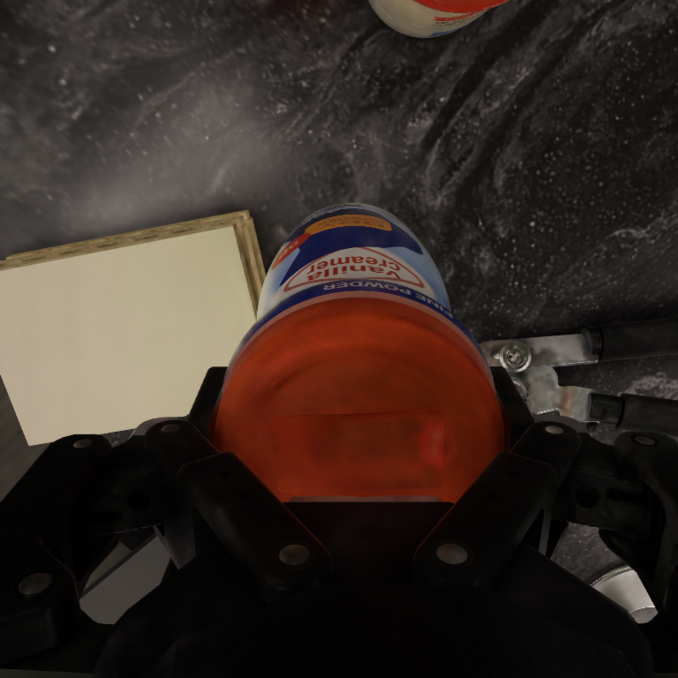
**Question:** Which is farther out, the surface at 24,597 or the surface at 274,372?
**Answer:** the surface at 274,372

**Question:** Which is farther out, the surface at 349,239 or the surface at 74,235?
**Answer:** the surface at 74,235

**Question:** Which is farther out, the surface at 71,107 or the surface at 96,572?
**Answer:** the surface at 96,572

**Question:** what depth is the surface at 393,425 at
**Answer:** 15.9 centimeters

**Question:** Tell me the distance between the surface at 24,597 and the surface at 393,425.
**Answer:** 8.7 centimeters

